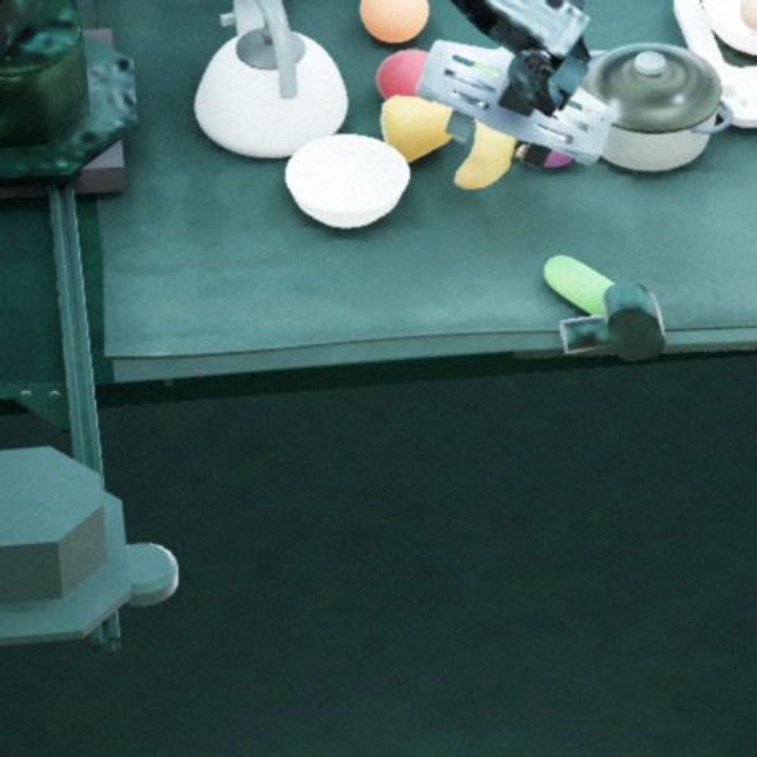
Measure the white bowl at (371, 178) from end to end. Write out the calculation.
Physical size ≈ 9.9 cm
Opposite edges: (285, 180), (408, 180)
Size in the image = 408 − 285 = 123 px
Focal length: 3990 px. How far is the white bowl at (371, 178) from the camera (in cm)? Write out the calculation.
Distance = focal length × physical size ÷ size in the image = 3990 × 9.9 ÷ 123 = 321.1 cm
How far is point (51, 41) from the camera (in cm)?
322.8
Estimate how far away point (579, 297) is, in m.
3.157
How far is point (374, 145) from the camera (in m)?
3.278
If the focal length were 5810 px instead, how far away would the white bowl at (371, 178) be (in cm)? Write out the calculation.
Distance = focal length × physical size ÷ size in the image = 5810 × 9.9 ÷ 123 = 467.6 cm
